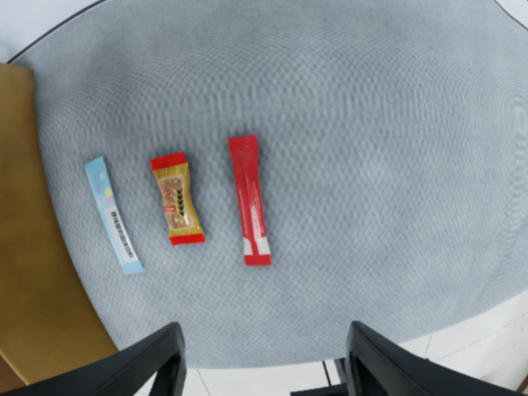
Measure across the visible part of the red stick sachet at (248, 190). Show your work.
Actual span ≈ 9.7 cm
Opposite edges: (242, 136), (258, 264)
Apparent span = sqrt((258 - 242)^2 + (264 - 136)^2) = 129 px
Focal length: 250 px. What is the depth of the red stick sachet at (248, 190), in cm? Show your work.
Depth = focal length * actual span / apparent span = 250 * 9.7 / 129 = 18.8 cm
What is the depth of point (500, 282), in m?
0.228
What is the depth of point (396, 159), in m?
0.177
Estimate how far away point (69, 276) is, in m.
0.181
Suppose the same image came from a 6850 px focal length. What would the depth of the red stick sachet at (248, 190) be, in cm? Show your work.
Depth = focal length * actual span / apparent span = 6850 * 9.7 / 129 = 515.1 cm
